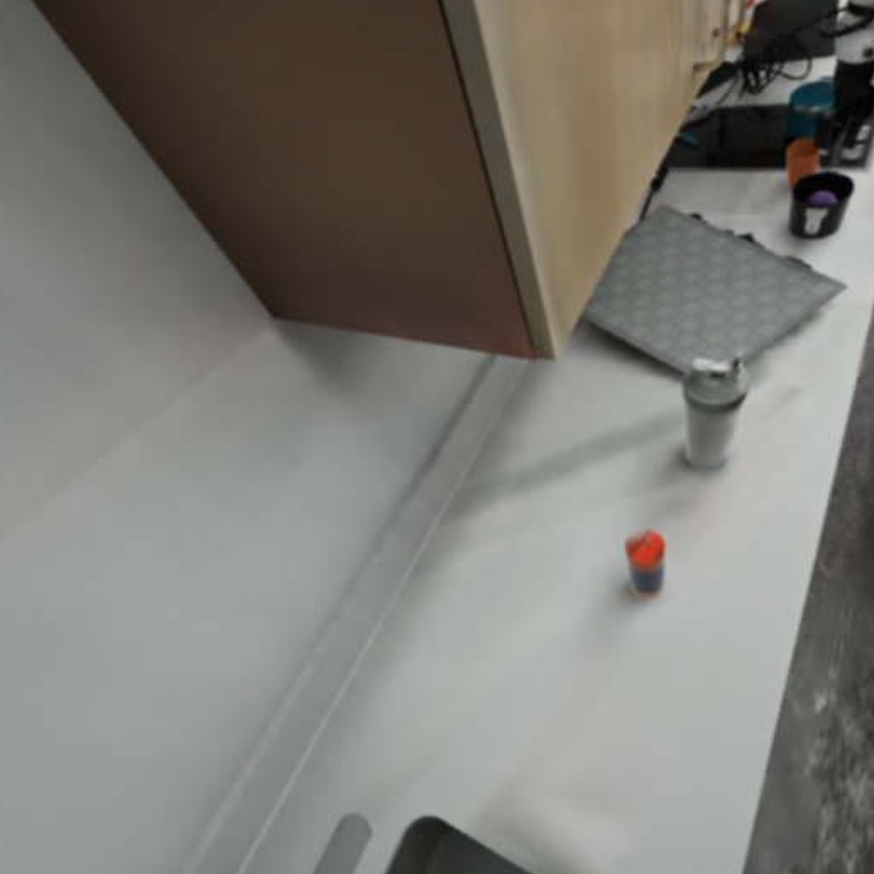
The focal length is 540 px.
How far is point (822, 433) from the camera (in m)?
0.91
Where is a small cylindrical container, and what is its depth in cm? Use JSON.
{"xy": [648, 585], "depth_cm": 79.2}
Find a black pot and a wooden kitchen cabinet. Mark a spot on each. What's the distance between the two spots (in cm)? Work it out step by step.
Black pot: at (832, 218), depth ≈ 110.0 cm
Wooden kitchen cabinet: at (579, 31), depth ≈ 35.5 cm
Offset in the image plane ≈ 67.5 cm
Depth offset = 110.0 − 35.5 = 74.5 cm
Distance = √(offset in the image plane² + depth offset²) = √(67.5² + 74.5²) = 100.5 cm
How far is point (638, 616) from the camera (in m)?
0.83
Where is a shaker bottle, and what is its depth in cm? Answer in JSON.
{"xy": [722, 406], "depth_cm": 76.7}
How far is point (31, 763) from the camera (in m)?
0.51
